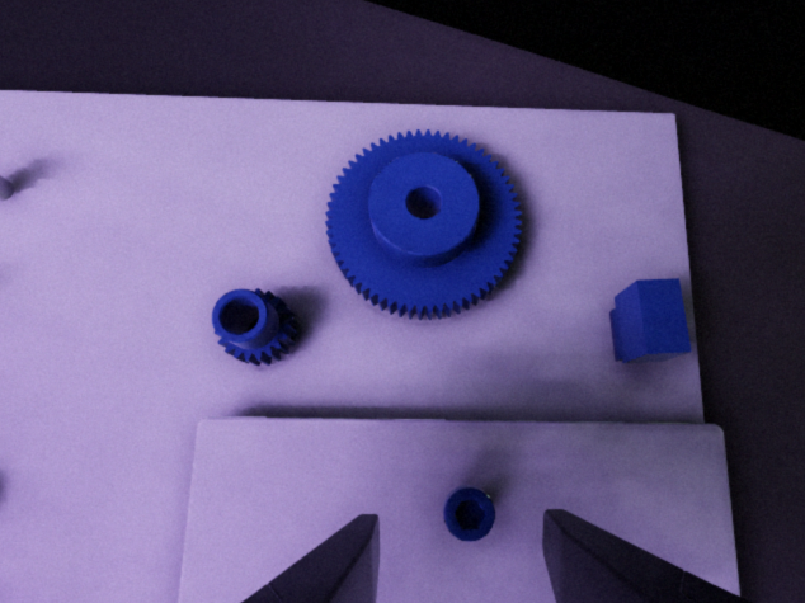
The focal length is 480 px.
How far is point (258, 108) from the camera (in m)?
0.17
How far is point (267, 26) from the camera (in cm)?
18.3
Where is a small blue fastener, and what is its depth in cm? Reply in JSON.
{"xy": [474, 514], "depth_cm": 12.2}
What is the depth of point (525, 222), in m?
0.16
